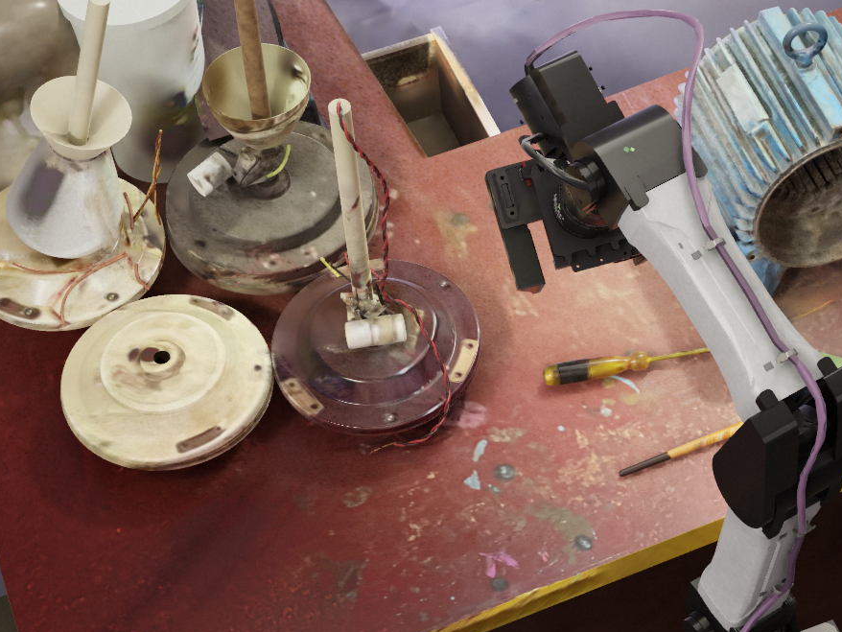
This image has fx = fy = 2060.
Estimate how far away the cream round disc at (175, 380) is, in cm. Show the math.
Actual size ≈ 20.6 cm
Edges: (61, 400), (272, 365)
Apparent size = √((272 − 61)² + (400 − 365)²) = 214 px
Distance = focal length × actual size / apparent size = 2060 × 20.6 / 214 = 198.3 cm
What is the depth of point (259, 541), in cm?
196.0
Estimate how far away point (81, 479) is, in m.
2.017
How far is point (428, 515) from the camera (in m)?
1.969
